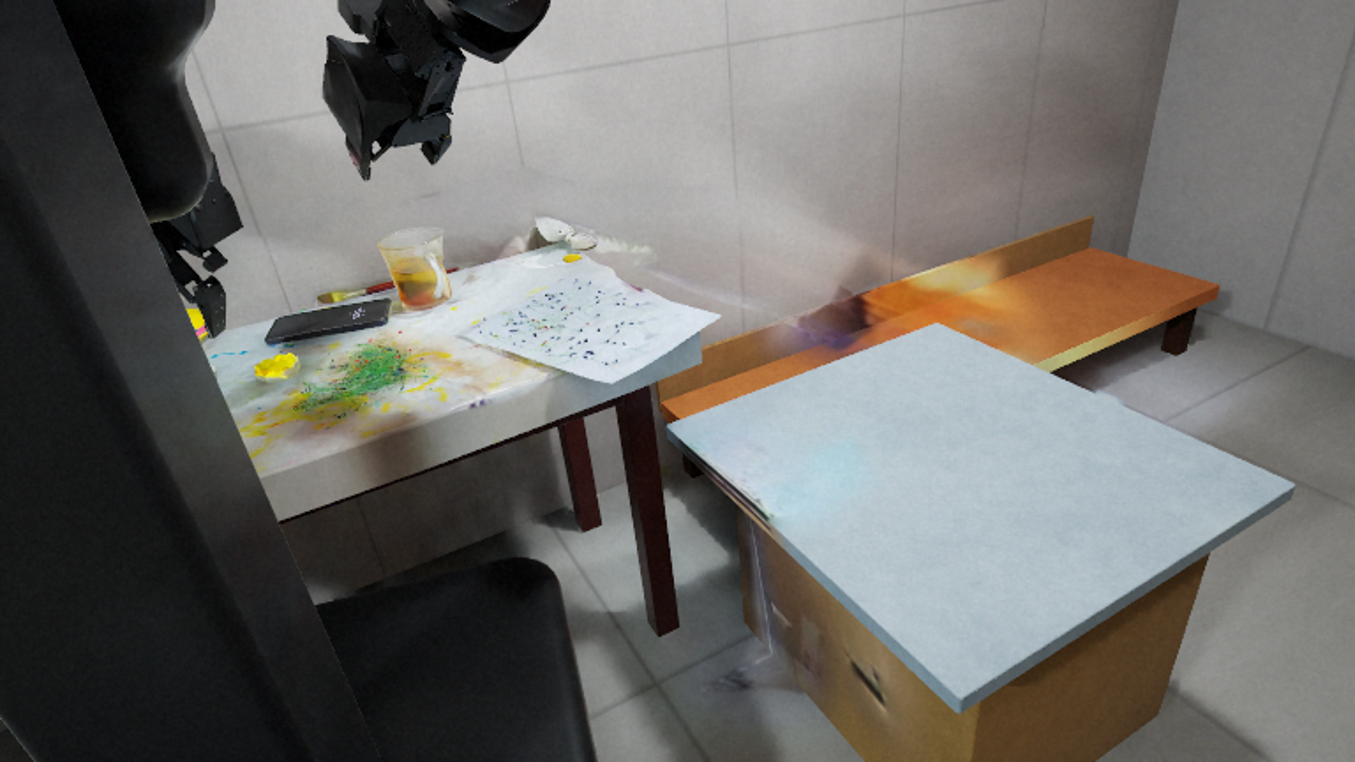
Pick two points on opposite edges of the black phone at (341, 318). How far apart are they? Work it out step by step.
Real size: about 16.6 cm
Edges: (268, 331), (389, 311)
Apparent size = sqrt((389 - 268)^2 + (331 - 311)^2) = 123 px
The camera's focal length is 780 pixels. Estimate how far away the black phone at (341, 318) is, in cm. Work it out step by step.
Depth = focal length * real size / apparent size = 780 * 16.6 / 123 = 105.3 cm
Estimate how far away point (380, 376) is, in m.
0.958
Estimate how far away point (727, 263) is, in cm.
152.6
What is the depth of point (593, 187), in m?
1.328
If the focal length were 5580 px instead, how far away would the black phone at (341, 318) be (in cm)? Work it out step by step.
Depth = focal length * real size / apparent size = 5580 * 16.6 / 123 = 753.1 cm
